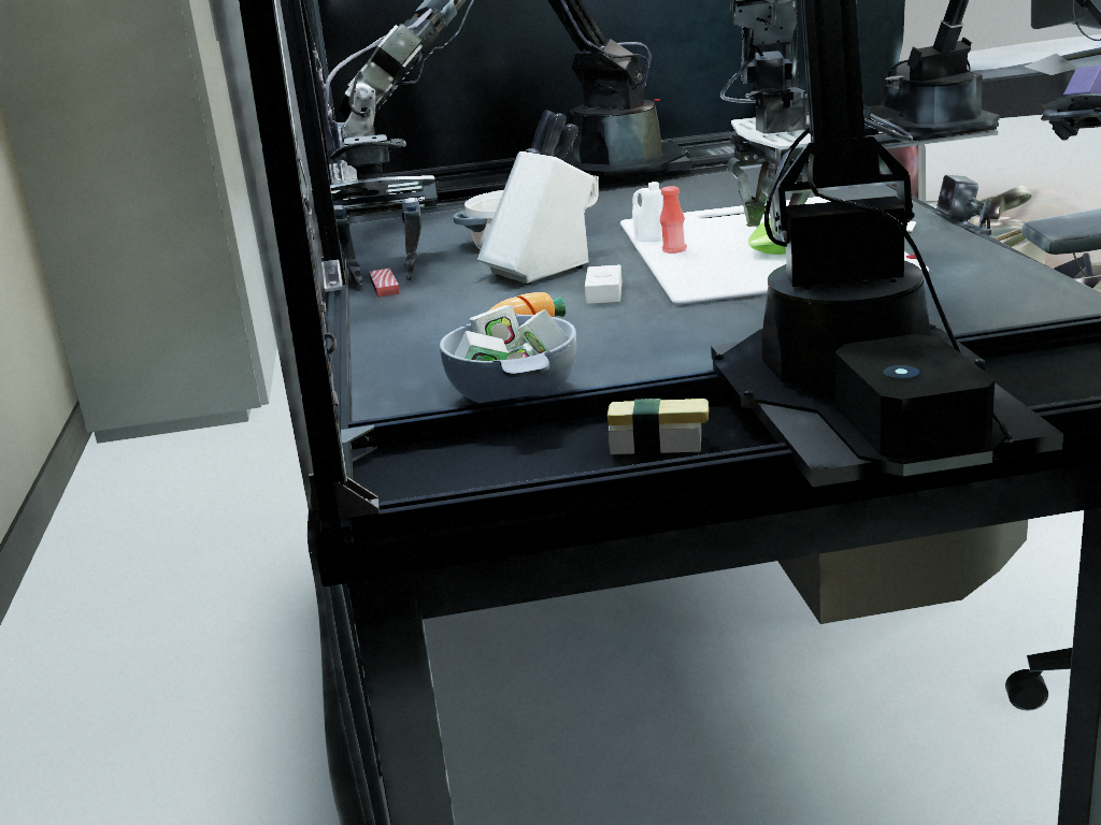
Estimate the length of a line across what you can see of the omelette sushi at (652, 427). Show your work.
Physical size ≈ 7.2 cm
Edge pixels: (608, 427), (700, 427)
Apparent size = 700 - 608 = 92 px
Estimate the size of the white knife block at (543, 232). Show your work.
Physical size ≈ 14.2 cm
Edge pixels: (524, 282), (569, 164)
Apparent size = √((569 - 524)² + (282 - 164)²) = 126 px
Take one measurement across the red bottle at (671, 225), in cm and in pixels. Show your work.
Physical size ≈ 7.7 cm
Edge pixels: (669, 186), (674, 253)
Apparent size = √((674 - 669)² + (253 - 186)²) = 67 px
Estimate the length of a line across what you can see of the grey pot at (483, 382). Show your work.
Physical size ≈ 11.5 cm
Edge pixels: (443, 365), (576, 355)
Apparent size = √((576 - 443)² + (365 - 355)²) = 133 px
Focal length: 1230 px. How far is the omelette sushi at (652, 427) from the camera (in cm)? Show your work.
Depth = focal length × physical size / apparent size = 1230 × 7.2 / 92 = 96.3 cm
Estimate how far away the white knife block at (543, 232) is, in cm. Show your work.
Depth = focal length × physical size / apparent size = 1230 × 14.2 / 126 = 138.6 cm
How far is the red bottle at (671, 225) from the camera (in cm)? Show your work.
Depth = focal length × physical size / apparent size = 1230 × 7.7 / 67 = 141.4 cm
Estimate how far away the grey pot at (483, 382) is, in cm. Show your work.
Depth = focal length × physical size / apparent size = 1230 × 11.5 / 133 = 106.4 cm
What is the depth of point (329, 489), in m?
0.860
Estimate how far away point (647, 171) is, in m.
1.793
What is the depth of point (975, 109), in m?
1.897
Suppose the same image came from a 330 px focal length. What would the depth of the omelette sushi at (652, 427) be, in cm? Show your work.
Depth = focal length × physical size / apparent size = 330 × 7.2 / 92 = 25.8 cm
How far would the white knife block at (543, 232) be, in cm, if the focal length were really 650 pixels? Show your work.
Depth = focal length × physical size / apparent size = 650 × 14.2 / 126 = 73.3 cm
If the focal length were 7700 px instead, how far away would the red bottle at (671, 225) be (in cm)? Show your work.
Depth = focal length × physical size / apparent size = 7700 × 7.7 / 67 = 884.9 cm
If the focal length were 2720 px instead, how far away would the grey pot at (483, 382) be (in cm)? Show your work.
Depth = focal length × physical size / apparent size = 2720 × 11.5 / 133 = 235.2 cm
